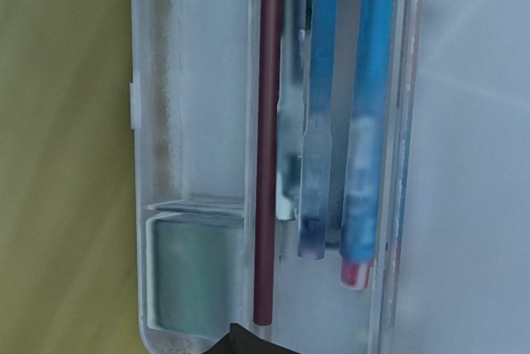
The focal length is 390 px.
which way to nudge the arm for the clear pen at 290,15, left or right
Answer in JSON.
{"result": "right"}
Give the up/down error between the gripper's forward axis and the maroon pencil at 268,153, measured in the wrist camera view. Answer in millimeters. Answer in JSON. Use signs: + is down.
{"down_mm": -64}
how far forward must the claw go to be level with the maroon pencil at 268,153
Answer in millimeters. Answer in JSON.
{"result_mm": 14}
Under 50 mm from my fingertips to the point at 312,45? Answer in JSON.
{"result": false}
What distance along the pointing axis separates the jaws from the clear pen at 290,15, in millimeters? Answer in JSON.
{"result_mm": 11}
Along the line the hand is pointing, how far ahead of the fingertips does the point at 161,123 lie, in millimeters? Answer in JSON.
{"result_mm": 32}
Do the fingers need to come up or go down in the wrist cam's view to aim at the clear pen at 290,15? Answer in JSON.
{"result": "up"}
Does the robot need to move its hand up or down, as its camera sees things, to point at the point at 361,11? Answer in JSON.
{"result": "up"}
